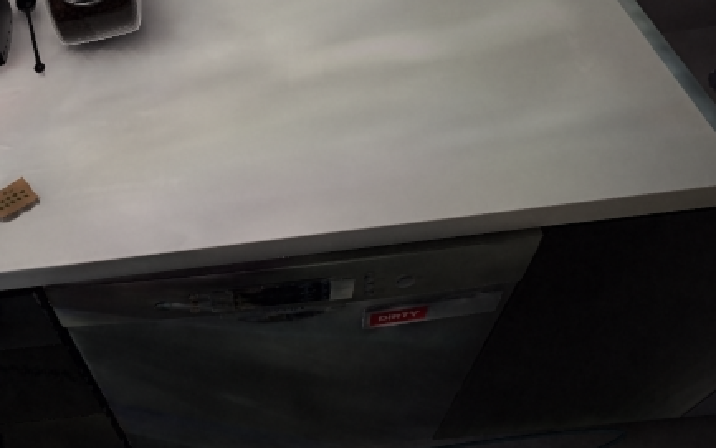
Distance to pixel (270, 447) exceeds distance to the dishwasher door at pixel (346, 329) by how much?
Around 361 millimetres

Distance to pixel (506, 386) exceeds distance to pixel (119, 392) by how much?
Around 283 millimetres

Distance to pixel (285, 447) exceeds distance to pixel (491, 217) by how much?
Around 499 millimetres

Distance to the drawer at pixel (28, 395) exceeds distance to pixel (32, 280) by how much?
Around 261 millimetres

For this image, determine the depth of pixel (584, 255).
Around 969 millimetres

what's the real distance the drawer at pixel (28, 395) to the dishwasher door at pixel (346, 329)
Around 534 millimetres

